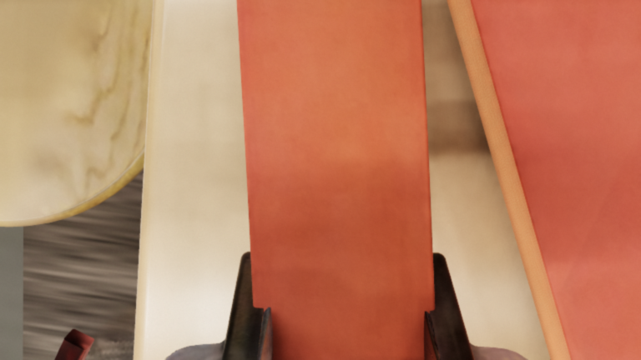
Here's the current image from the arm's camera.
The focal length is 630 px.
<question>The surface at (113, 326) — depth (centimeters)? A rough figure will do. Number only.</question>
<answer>136</answer>
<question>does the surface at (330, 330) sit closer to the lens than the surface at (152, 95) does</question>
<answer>yep</answer>
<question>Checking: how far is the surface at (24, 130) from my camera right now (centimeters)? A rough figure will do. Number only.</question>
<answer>51</answer>
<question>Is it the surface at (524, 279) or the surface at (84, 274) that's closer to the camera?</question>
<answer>surface at (524, 279)</answer>
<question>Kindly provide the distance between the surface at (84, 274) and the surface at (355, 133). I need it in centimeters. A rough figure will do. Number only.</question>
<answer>132</answer>
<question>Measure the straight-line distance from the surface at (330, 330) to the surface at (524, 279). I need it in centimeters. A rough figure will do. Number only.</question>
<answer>10</answer>
